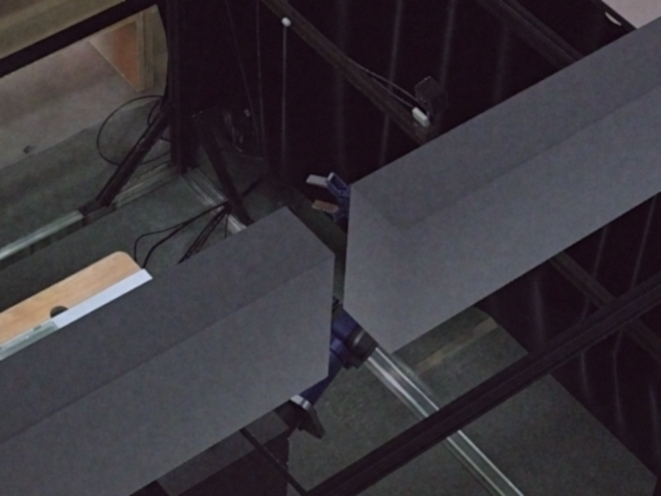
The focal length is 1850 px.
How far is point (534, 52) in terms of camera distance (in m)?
4.36

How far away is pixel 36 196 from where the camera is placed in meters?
5.85

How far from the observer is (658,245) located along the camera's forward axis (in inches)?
169.51

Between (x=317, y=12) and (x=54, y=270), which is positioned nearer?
(x=317, y=12)

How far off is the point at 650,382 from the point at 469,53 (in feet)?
3.08

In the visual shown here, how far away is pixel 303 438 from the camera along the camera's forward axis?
528.4cm

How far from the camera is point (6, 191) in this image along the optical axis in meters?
5.85

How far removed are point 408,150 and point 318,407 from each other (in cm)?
82.3

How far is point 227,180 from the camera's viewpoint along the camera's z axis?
18.771ft

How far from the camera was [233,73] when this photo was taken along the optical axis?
6.07 metres

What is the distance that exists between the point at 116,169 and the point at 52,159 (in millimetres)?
210

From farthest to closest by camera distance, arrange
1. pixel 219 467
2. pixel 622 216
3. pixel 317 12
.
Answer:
pixel 317 12, pixel 622 216, pixel 219 467

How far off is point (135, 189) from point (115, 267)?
3.444 ft

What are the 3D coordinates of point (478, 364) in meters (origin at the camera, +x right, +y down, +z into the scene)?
(0.441, 0.346, 5.489)

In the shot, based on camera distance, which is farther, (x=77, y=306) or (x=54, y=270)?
(x=54, y=270)

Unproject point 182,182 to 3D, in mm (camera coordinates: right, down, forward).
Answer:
(-475, -211, 5914)

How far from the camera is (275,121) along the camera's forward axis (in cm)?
569.3

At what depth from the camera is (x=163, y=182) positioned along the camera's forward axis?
5.89 metres

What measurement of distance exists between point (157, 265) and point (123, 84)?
81.1 centimetres

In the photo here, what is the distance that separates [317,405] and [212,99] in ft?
4.07

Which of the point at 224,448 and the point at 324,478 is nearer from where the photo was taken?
the point at 224,448

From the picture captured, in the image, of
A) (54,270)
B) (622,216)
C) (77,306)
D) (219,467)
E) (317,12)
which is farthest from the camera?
(54,270)

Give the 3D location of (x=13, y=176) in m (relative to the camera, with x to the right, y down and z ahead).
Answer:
(-1.011, -0.226, 5.897)
